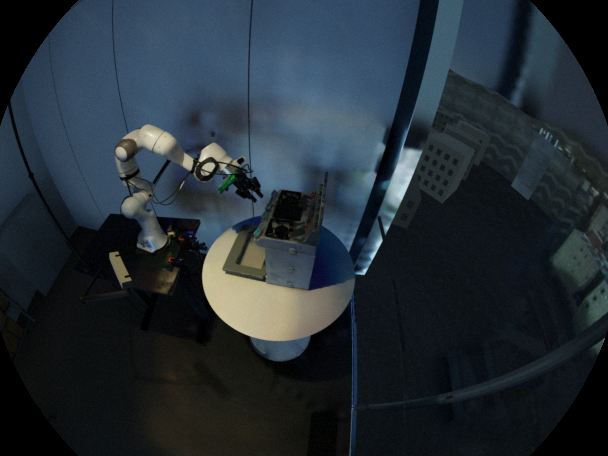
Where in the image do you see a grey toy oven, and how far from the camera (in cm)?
(295,250), 93.5 cm

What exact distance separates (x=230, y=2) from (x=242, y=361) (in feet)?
9.178

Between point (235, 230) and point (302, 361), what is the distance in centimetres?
136.2

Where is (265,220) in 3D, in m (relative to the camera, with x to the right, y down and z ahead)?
(-0.180, -0.036, 1.015)

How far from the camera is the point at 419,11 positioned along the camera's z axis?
749 millimetres

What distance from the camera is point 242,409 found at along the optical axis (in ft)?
4.623

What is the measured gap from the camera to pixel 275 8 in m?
0.842

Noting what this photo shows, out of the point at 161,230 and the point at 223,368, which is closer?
the point at 161,230

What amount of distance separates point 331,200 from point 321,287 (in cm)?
88.1

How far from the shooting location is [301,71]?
114.5 centimetres

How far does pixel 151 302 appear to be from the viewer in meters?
1.834

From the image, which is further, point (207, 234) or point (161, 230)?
point (207, 234)

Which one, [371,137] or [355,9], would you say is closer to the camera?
[355,9]

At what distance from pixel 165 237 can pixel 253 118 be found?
990mm

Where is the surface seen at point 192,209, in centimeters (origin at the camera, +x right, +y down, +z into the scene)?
(-113.0, -19.0, 204.4)

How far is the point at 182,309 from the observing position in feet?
6.585

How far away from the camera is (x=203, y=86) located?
1.212 metres

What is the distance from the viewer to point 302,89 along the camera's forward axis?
1.229 meters
